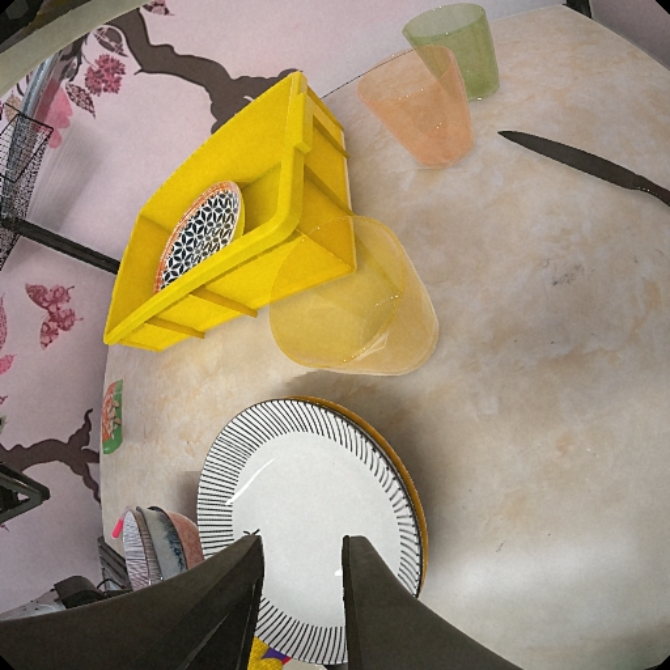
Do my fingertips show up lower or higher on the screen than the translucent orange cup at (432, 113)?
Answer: lower
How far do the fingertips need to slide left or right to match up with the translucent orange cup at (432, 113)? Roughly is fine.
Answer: right 3 in
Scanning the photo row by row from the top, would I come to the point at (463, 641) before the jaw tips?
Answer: no
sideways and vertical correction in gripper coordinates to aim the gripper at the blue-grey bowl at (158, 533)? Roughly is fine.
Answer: left 6 in and down 5 in
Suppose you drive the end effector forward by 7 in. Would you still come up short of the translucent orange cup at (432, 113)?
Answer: no
